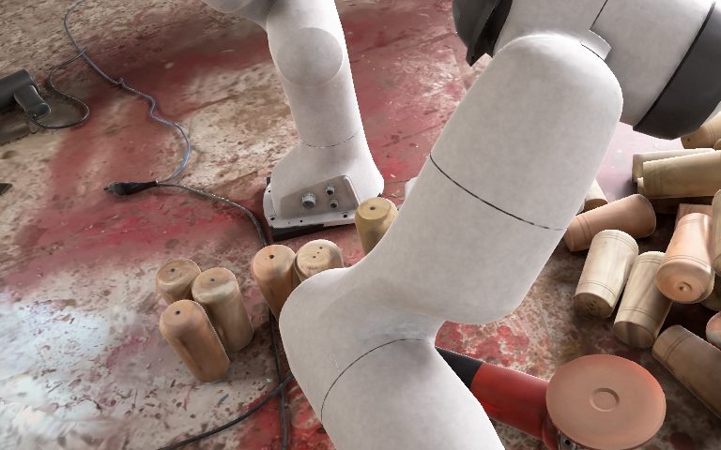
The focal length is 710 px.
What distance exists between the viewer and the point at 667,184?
3.443 feet

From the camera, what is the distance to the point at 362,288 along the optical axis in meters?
0.527

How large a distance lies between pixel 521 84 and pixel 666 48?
11.7 cm

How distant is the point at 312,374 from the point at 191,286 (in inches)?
20.84

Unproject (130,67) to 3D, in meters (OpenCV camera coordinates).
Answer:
(-0.598, -0.408, 1.849)

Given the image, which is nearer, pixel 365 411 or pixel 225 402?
pixel 365 411

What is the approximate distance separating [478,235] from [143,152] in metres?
1.222

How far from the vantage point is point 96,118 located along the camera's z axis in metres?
1.688

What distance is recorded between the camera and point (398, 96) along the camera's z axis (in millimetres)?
1524

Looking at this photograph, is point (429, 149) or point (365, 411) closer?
point (365, 411)

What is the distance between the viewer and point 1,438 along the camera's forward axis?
1.047 m

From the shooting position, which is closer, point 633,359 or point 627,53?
point 627,53

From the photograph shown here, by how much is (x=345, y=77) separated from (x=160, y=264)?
1.568ft

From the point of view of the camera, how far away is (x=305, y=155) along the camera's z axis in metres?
1.203

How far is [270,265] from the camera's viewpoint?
1026mm

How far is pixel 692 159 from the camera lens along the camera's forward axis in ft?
3.412

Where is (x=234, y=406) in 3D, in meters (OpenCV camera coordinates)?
(-0.180, 0.258, 1.014)
